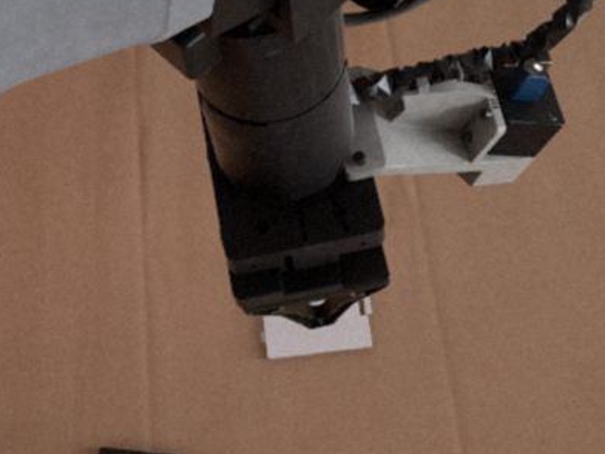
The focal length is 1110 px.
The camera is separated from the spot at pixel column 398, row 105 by 17.7 inches.
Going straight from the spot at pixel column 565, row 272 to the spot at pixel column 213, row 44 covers 14.1 inches.
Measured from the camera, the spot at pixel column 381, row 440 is 23.9 inches away.
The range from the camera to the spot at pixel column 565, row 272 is 25.6 inches.
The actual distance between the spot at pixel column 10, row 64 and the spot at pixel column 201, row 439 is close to 14.9 inches.
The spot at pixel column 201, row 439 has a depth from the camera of 24.1 inches.
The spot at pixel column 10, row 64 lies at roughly 10.5 inches from the camera.
